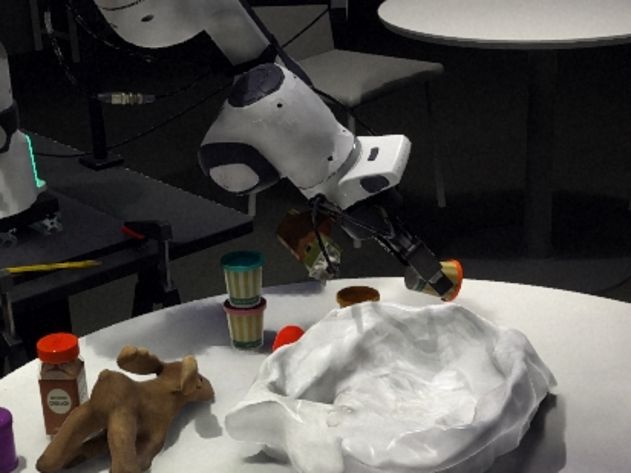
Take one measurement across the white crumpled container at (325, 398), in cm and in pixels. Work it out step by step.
Real size ≈ 25.0 cm
Edge pixels: (296, 341), (503, 454)
Apparent size = √((503 − 296)² + (454 − 341)²) = 236 px
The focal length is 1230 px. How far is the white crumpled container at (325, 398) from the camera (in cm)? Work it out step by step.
Distance from the camera = focal length × real size ÷ apparent size = 1230 × 25.0 ÷ 236 = 130.3 cm
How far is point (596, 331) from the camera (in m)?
1.438
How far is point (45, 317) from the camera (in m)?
1.675
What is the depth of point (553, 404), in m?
1.292
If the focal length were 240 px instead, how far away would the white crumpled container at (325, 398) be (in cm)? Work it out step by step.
Distance from the camera = focal length × real size ÷ apparent size = 240 × 25.0 ÷ 236 = 25.4 cm
